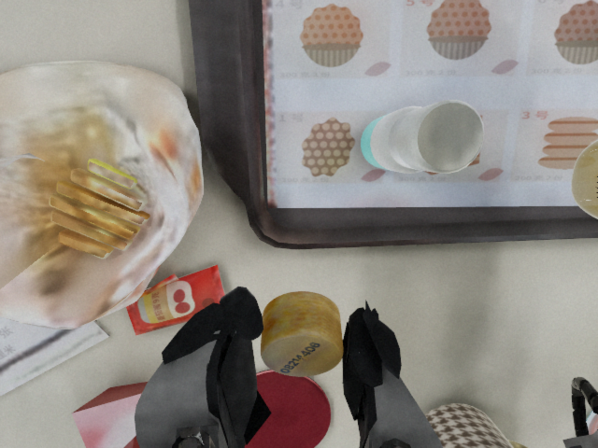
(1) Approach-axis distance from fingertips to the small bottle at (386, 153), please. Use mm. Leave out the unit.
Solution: 91
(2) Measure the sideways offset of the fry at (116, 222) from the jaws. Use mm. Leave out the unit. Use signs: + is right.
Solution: -125
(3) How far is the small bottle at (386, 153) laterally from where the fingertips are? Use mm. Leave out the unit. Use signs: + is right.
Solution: 47
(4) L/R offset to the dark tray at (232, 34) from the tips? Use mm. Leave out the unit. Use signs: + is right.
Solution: -44
